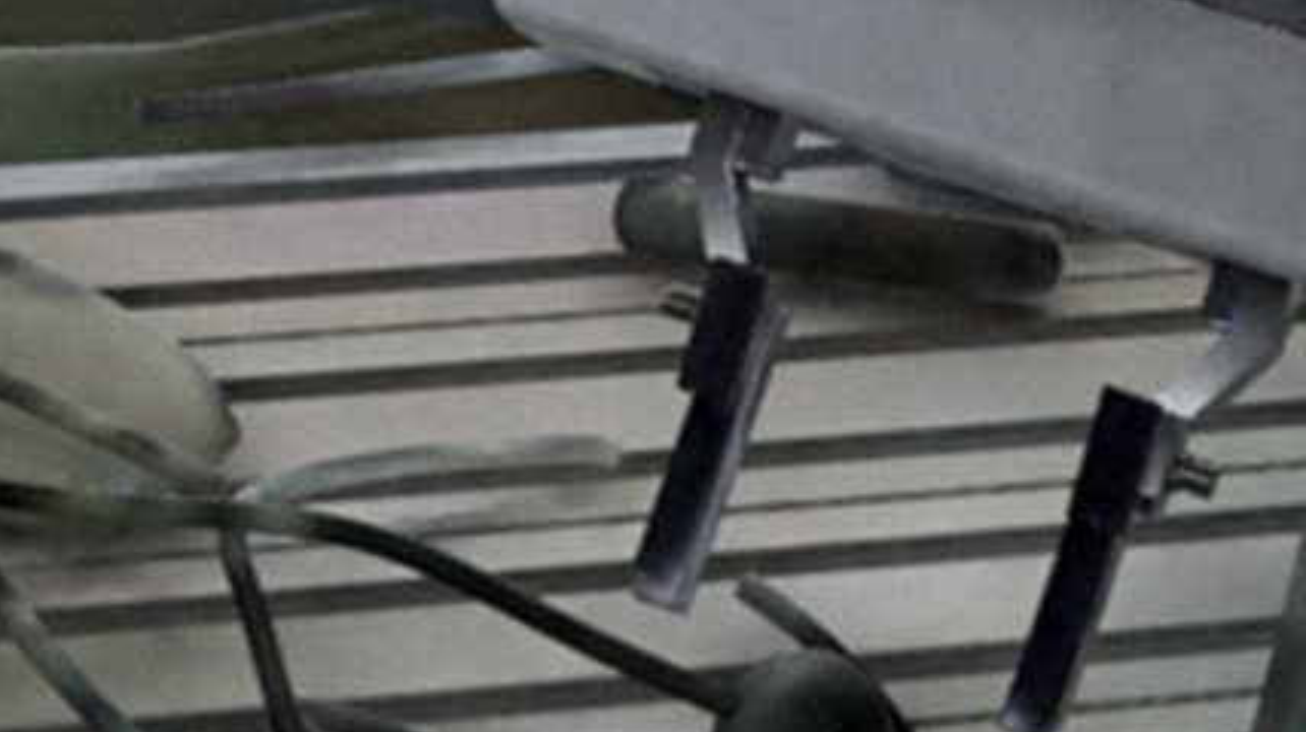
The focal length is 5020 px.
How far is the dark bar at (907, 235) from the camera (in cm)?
100.4
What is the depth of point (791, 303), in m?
1.005
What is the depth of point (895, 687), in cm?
91.5
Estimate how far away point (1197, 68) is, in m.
0.859
